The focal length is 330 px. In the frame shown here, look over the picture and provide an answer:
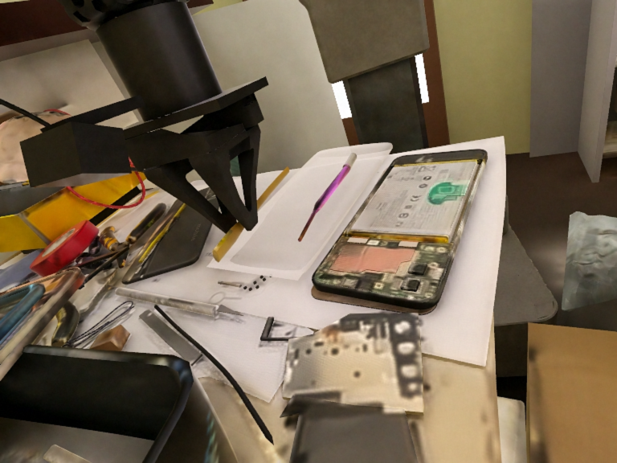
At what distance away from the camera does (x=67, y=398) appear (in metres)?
0.157

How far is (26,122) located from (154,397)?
55.7 cm

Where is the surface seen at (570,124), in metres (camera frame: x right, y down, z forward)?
(1.140, -0.466, 1.439)

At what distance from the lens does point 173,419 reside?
0.298 ft

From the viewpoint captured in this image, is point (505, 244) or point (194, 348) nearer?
point (194, 348)

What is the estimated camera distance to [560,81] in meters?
1.362

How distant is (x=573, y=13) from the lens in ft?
4.022

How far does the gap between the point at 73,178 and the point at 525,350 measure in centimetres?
84.4

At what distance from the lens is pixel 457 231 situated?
0.646 feet

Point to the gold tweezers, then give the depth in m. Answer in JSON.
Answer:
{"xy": [222, 249], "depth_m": 0.241}

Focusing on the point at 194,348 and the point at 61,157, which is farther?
the point at 194,348

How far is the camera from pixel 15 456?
0.145 metres

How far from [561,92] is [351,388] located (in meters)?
1.744

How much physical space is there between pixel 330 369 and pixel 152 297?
159mm

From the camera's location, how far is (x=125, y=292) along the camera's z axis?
0.878 ft

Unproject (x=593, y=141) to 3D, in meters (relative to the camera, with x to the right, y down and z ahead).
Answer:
(1.081, -0.340, 1.256)

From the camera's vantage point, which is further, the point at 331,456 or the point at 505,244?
the point at 505,244

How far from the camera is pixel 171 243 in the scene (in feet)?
1.042

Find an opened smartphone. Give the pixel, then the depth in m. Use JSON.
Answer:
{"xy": [426, 211], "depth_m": 0.214}

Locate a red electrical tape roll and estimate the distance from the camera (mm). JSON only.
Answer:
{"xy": [87, 234], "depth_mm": 367}
